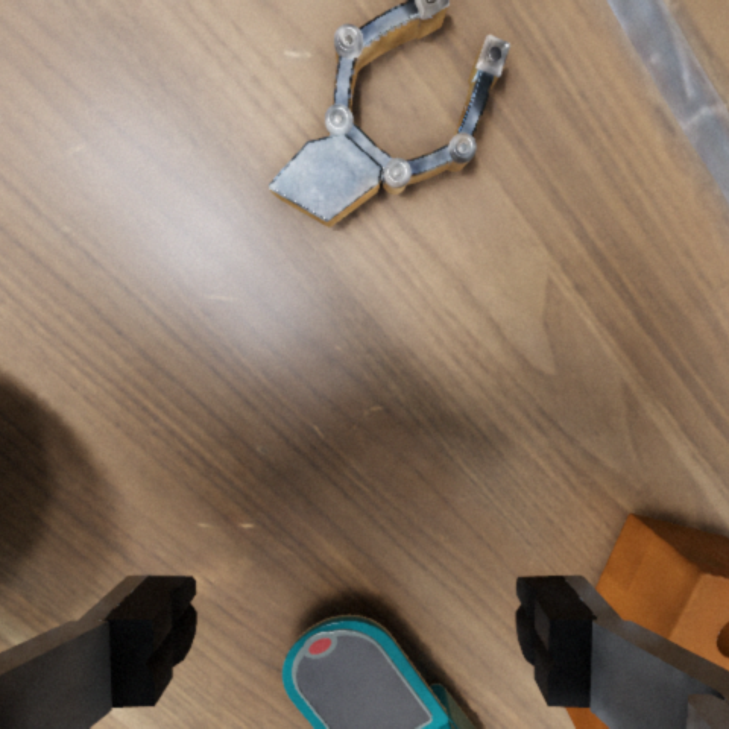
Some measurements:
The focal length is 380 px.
- What's the left-right, up-down, front-back correction to get the jaws on the spot at pixel (336, 113)?
- 0.8 cm left; 13.8 cm up; 3.7 cm forward
- Do we move right or left to line up with the spot at pixel (160, 371)?
- Left
- Estimate how much forward motion is left before the fingertips draw even with the spot at pixel (160, 371).
- ~5.8 cm
